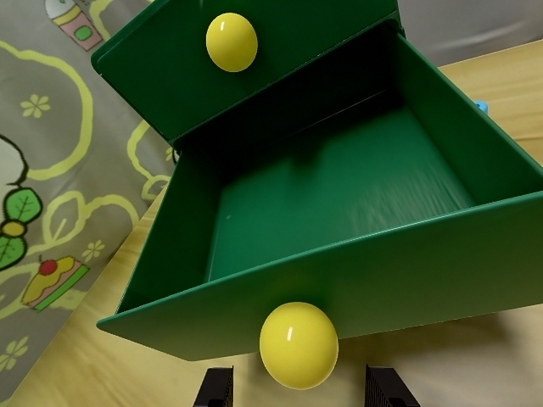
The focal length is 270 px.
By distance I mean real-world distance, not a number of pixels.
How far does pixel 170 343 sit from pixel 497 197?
172 mm

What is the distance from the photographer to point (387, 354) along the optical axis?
0.630 feet

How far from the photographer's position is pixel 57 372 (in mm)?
369

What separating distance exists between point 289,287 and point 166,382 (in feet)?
0.812

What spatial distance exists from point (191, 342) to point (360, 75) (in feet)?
0.793

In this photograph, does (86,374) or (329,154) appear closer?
(329,154)

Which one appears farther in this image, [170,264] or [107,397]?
[107,397]

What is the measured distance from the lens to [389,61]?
219 mm

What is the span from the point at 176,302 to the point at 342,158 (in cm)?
16.1

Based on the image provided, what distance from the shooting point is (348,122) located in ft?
0.800

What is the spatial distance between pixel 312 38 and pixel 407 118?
95 millimetres

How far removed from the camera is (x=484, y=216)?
0.073 metres

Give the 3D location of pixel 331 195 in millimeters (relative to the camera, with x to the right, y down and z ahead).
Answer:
(44, -6, 199)

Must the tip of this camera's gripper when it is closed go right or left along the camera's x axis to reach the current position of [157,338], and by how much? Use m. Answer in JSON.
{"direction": "left", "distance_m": 0.069}

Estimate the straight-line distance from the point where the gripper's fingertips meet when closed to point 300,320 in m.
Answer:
0.021

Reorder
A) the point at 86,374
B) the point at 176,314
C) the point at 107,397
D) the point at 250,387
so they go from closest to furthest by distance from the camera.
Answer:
the point at 176,314, the point at 250,387, the point at 107,397, the point at 86,374

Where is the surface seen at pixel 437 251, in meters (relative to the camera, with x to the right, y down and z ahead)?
(0.052, 0.015, 0.085)

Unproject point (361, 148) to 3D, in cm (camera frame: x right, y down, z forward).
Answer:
(7.1, -4.3, 21.3)

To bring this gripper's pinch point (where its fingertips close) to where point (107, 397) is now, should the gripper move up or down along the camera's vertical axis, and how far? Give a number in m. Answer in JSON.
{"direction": "down", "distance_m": 0.150}

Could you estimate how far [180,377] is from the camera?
0.266 m

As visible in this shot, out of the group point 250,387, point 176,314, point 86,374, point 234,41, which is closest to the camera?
point 176,314

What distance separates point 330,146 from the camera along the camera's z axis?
23.6 cm

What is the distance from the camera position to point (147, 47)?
0.179 meters

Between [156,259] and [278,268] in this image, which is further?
[156,259]

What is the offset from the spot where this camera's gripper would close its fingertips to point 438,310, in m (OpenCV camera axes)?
(0.060, -0.019, 0.019)

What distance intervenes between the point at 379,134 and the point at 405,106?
1.25 inches

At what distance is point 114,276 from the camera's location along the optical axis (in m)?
0.450
